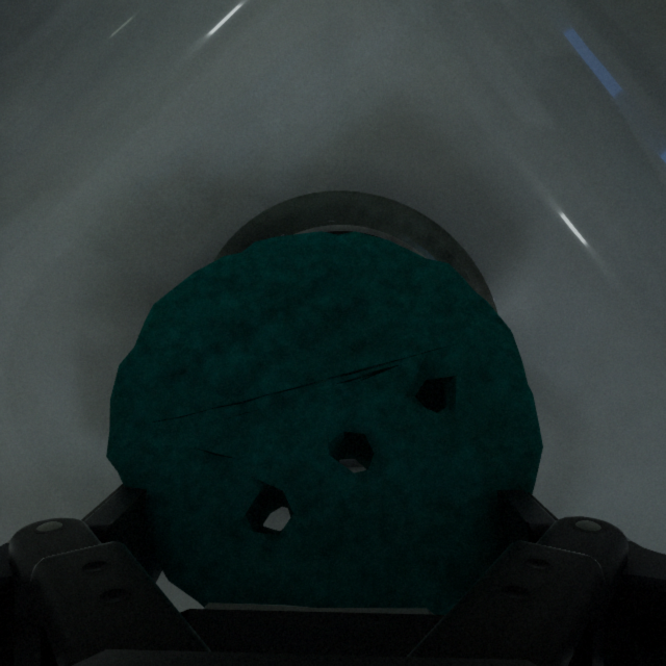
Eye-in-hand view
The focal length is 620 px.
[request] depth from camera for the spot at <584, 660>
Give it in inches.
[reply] The camera is separated from the spot at <584, 660> by 3.1 in.
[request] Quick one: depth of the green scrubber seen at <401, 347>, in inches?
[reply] Seen from the camera, the green scrubber seen at <401, 347> lies at a depth of 5.6 in.
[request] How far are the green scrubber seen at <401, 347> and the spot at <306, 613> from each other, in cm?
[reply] Between the green scrubber seen at <401, 347> and the spot at <306, 613>, the distance is 7.3 cm.
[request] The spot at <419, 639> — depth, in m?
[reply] The camera is separated from the spot at <419, 639> by 0.074 m.
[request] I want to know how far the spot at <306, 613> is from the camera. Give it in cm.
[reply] The spot at <306, 613> appears at a camera distance of 7.8 cm.
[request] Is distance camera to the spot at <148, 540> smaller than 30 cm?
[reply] Yes.
